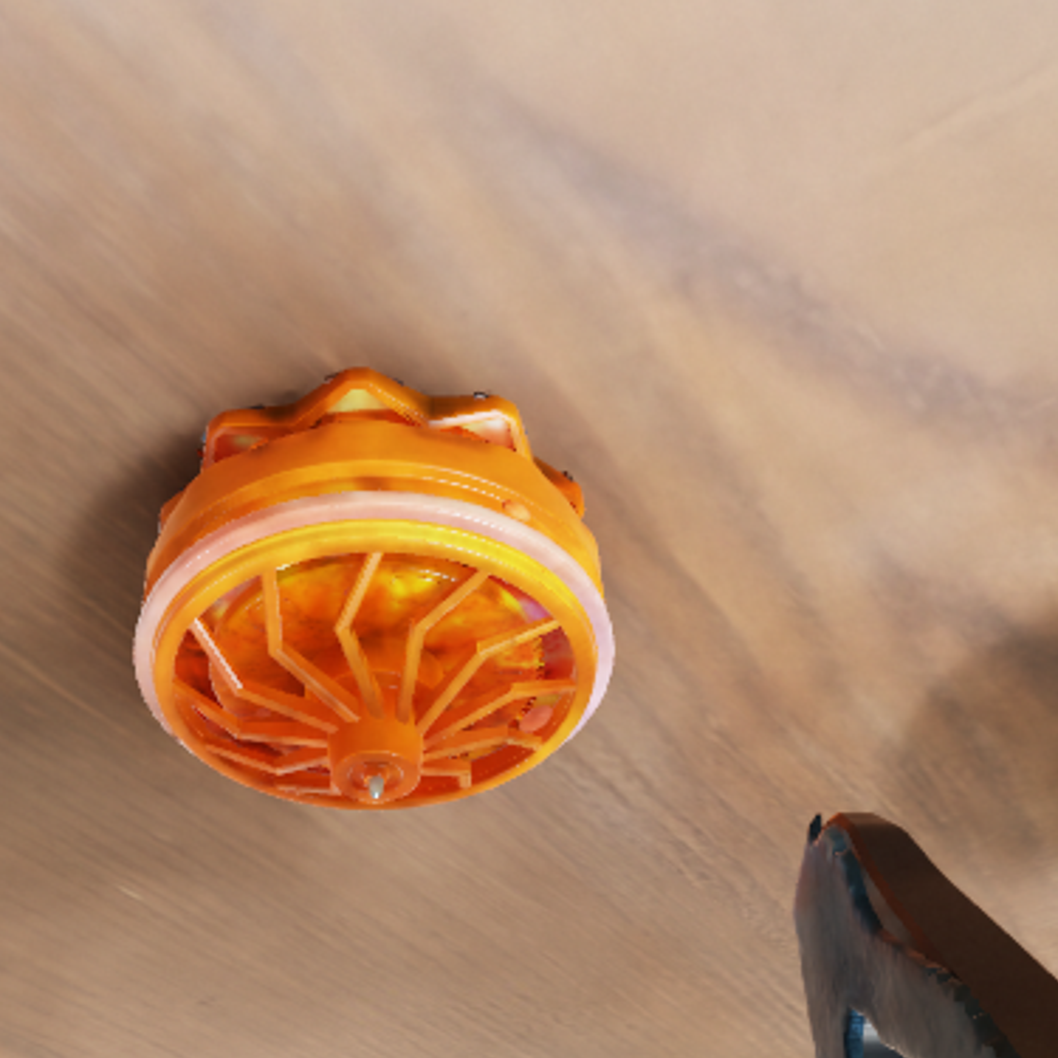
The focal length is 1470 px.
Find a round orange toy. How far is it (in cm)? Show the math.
Position in the image: (466, 571)
Endpoints: (155, 546), (614, 646)
Size in pixels = sqrt((614 - 155)^2 + (646 - 546)^2) = 470 px
Actual size: about 5.0 cm
Distance from the camera = focal length * actual size / size in pixels = 1470 * 5.0 / 470 = 15.6 cm
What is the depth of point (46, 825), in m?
0.22
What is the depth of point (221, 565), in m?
0.14
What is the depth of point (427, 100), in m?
0.14
